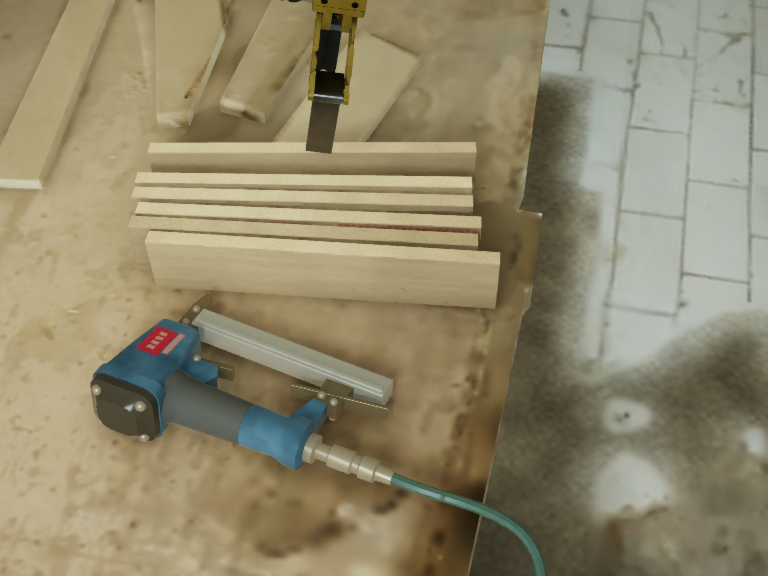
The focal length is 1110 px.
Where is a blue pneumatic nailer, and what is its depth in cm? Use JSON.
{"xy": [160, 365], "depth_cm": 84.6}
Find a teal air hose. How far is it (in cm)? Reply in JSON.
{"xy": [513, 528], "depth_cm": 79.8}
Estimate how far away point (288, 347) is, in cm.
89.0
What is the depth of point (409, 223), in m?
0.93
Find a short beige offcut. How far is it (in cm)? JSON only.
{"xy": [282, 30], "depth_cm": 117.9}
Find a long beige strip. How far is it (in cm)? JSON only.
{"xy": [80, 18], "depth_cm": 119.6}
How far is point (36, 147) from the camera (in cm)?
106.2
